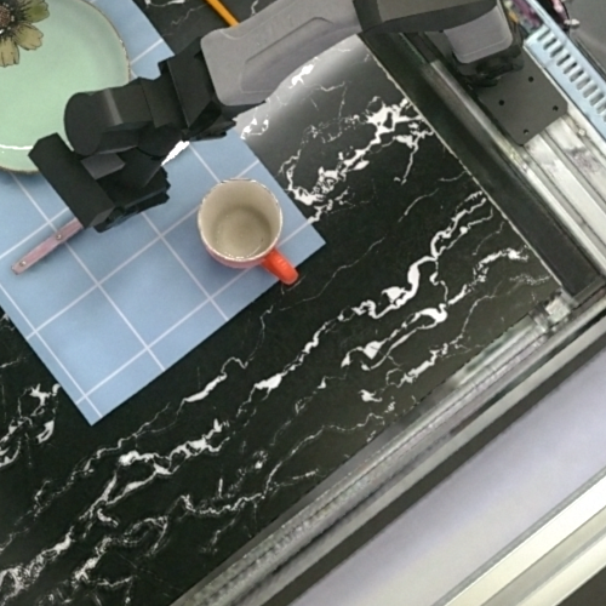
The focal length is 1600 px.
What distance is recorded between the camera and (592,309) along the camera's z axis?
65.58 inches

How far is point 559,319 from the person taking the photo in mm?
1665

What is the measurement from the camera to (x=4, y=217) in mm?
1653

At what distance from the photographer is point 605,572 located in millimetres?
2377

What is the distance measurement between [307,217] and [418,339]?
17.1 cm

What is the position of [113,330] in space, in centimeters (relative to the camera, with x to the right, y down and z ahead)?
(-19.5, 2.8, 164.5)

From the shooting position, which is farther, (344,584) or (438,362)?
(438,362)

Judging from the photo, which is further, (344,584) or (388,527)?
(388,527)

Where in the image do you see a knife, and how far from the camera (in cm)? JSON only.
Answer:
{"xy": [18, 269], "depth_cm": 164.0}

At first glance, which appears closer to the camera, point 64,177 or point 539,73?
point 64,177

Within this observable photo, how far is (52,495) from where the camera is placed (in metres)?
1.625

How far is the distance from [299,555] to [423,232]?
357mm

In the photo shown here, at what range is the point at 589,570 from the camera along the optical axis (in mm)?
683

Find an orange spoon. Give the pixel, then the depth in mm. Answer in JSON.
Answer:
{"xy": [228, 17], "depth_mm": 1677}

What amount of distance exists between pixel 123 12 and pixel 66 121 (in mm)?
271

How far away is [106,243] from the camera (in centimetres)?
165.6

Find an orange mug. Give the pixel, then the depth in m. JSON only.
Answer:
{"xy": [228, 215], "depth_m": 1.652}

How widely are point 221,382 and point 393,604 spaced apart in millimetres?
734

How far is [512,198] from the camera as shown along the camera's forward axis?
5.512 ft

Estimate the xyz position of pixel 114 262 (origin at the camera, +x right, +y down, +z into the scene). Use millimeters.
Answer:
(-195, -42, 1654)
